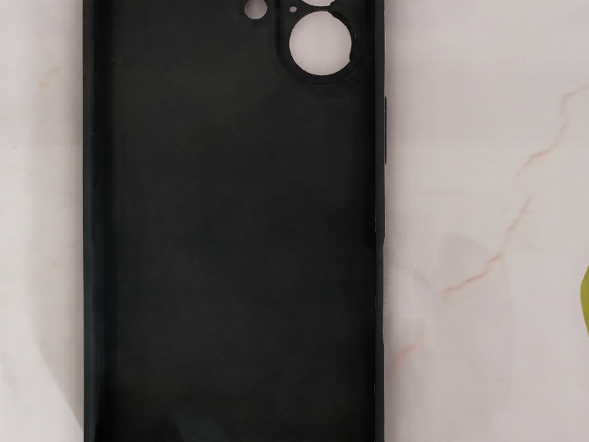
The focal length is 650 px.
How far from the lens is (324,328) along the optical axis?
0.538 feet

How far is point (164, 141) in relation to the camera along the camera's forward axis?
0.548ft

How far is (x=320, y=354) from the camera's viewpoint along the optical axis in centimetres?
16.4

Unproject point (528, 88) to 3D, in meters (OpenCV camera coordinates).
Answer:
(0.059, -0.033, 0.164)

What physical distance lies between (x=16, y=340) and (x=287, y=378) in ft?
0.239

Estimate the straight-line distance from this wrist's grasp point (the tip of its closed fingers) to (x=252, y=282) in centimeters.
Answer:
6.5

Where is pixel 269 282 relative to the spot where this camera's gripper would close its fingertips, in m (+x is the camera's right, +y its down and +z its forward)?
(-0.004, 0.010, 0.063)

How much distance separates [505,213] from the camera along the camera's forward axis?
0.163 meters

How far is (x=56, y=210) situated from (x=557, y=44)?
136mm

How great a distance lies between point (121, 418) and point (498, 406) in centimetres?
9.6

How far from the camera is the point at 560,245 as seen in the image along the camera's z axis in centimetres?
16.3

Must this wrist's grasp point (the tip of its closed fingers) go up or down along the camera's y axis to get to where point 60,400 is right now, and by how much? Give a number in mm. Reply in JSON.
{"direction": "down", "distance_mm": 41}

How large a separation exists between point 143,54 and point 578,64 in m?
0.111

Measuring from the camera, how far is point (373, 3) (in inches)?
6.43

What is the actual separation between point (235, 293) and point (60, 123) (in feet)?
0.213

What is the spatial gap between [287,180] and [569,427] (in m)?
0.093

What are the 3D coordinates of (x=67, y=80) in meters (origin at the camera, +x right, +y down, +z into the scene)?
(-0.060, -0.037, 0.171)

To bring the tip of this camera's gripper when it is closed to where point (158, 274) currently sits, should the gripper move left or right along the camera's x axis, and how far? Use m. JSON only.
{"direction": "left", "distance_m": 0.033}

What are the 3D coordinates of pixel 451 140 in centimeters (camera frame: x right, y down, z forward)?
(4.0, -2.0, 16.4)

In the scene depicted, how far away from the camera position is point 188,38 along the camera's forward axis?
0.548ft

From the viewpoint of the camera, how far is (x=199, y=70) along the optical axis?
0.547 feet

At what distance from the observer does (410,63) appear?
16.5 centimetres
